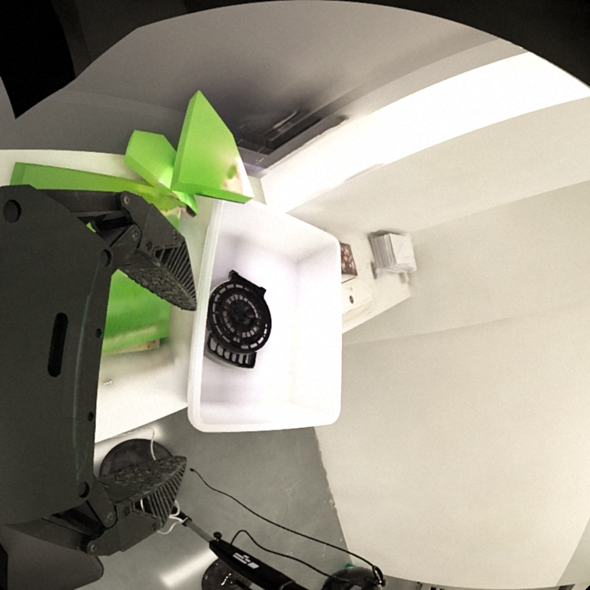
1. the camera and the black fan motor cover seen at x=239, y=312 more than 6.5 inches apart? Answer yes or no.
Yes
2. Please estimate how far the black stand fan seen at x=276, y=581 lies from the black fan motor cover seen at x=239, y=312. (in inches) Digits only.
23.4
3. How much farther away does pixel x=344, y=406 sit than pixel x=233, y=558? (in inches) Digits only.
46.4
